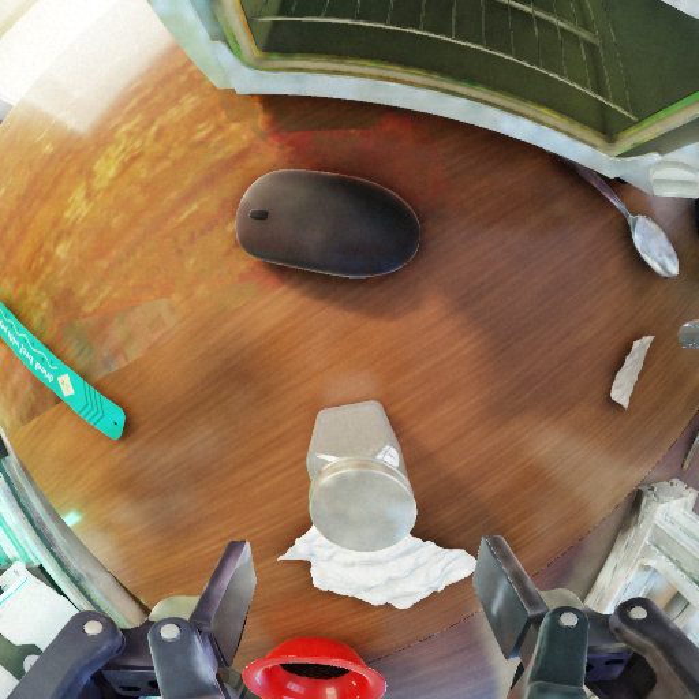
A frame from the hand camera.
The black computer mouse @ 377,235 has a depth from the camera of 19 centimeters.
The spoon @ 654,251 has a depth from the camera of 21 centimeters.
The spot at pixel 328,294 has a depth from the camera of 22 centimeters.
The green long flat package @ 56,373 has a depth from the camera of 22 centimeters.
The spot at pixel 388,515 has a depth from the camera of 13 centimeters.
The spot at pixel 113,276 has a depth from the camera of 22 centimeters.
